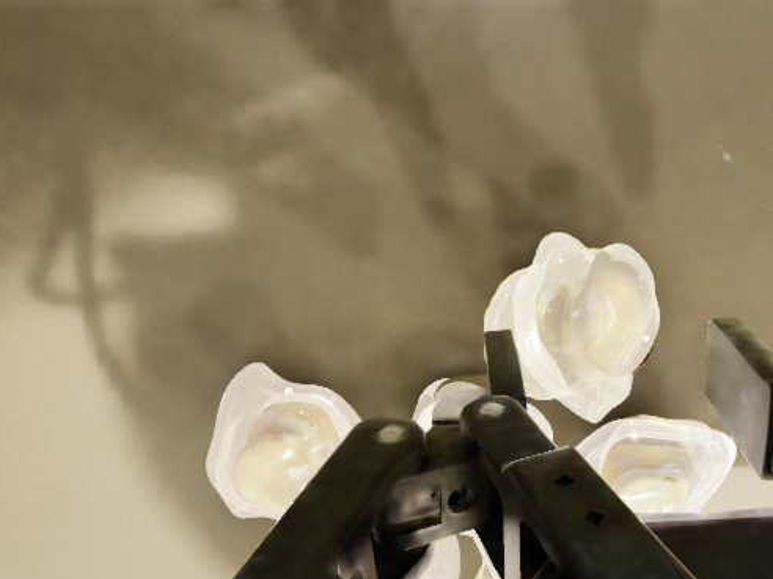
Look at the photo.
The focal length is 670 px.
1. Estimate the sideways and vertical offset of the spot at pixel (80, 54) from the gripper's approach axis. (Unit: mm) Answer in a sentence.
In the gripper's own frame, pointing the fingers straight at the spot at pixel (80, 54) calls for a shift of 131mm left and 73mm up.
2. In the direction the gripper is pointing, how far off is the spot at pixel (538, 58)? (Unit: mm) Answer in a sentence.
Depth-wise, along the approach, the spot at pixel (538, 58) lies in front of the fingers by 26mm.
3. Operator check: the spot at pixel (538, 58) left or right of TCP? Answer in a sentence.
Relative to the end effector, the spot at pixel (538, 58) falls on the left.
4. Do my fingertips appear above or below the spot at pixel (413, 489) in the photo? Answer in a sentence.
The fingertips appear above the spot at pixel (413, 489) in the photo.
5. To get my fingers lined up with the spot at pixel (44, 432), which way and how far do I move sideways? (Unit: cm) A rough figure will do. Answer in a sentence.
Measured sideways from the fingers, the position of the spot at pixel (44, 432) is 17cm left.
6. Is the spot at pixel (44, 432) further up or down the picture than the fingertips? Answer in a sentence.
In the picture, the spot at pixel (44, 432) appears further down.
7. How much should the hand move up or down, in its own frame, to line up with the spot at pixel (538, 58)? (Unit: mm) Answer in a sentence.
The up/down offset of the spot at pixel (538, 58) from the tool axis, in the tool frame, is 71mm up.
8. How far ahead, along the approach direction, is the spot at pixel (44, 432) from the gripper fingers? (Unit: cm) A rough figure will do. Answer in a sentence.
The remaining forward travel before the fingers are even with the spot at pixel (44, 432) is 3cm.
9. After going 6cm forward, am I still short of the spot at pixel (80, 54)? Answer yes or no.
no
